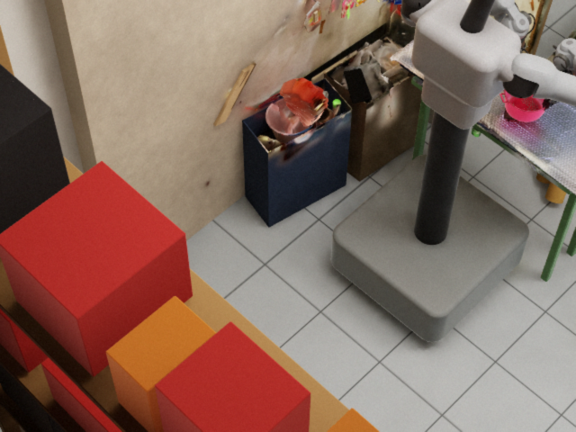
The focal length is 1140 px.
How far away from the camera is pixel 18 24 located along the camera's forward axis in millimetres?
3347

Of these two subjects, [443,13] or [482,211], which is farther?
[482,211]

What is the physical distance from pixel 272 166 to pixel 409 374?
0.96 m

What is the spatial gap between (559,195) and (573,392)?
877 mm

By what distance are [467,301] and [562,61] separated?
103.4 cm

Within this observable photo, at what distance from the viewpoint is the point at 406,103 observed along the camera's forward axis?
468.9 cm

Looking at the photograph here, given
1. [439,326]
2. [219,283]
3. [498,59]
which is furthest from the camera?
[219,283]

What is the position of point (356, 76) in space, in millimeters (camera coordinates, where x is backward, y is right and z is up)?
(-4551, 274, 554)

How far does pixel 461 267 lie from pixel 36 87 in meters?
1.74

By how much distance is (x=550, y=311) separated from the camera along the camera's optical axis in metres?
4.53

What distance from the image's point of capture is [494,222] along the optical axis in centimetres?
445.8

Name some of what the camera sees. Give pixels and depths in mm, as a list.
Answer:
- blue box (291, 189): 4635 mm
- board (229, 104): 4279 mm
- red plastic bag (297, 93): 4141 mm

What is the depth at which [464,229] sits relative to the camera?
4440 millimetres

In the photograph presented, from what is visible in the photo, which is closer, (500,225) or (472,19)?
(472,19)

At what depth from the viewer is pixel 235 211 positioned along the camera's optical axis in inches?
188.95

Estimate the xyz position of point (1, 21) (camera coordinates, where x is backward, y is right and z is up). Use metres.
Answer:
(-3.286, -0.825, 0.561)

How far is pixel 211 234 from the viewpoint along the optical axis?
4730 mm

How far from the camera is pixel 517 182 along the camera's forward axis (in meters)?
4.90
